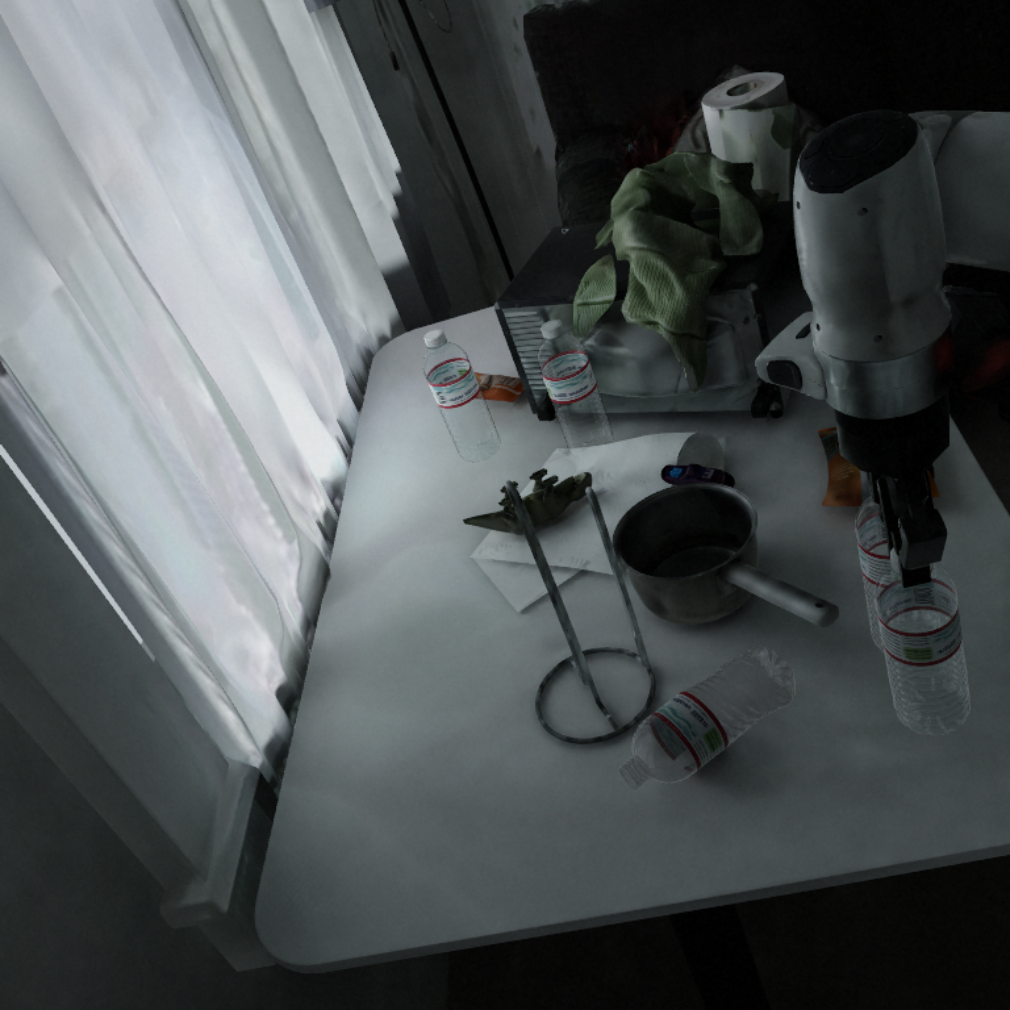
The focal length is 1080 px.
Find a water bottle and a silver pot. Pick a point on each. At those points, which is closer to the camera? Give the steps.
Water bottle: at (925, 695), depth ≈ 89.8 cm
Silver pot: at (710, 563), depth ≈ 119.4 cm
Depths: 89.8 < 119.4
Answer: water bottle
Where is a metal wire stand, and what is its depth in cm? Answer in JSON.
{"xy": [513, 493], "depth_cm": 93.8}
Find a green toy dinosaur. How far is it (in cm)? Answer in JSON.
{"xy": [546, 497], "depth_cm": 130.6}
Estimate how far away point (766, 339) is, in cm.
128.5
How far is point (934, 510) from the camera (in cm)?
75.3
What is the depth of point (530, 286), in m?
1.419
